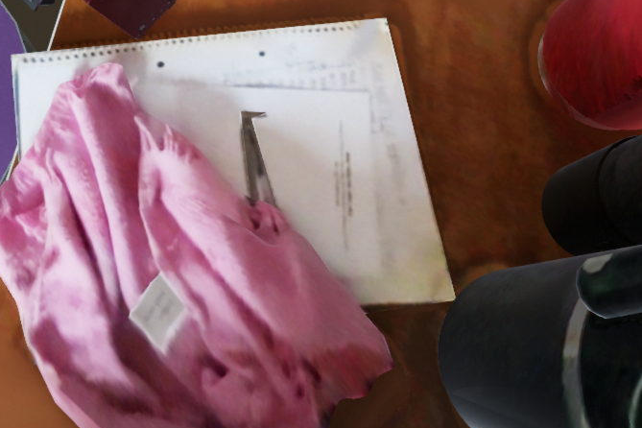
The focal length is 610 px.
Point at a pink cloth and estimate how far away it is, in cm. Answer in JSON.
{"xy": [245, 344], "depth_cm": 40.6}
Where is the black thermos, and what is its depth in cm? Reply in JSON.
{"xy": [511, 368], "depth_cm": 31.1}
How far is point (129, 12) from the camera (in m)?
0.359
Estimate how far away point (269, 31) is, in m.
0.491
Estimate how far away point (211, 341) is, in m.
0.413
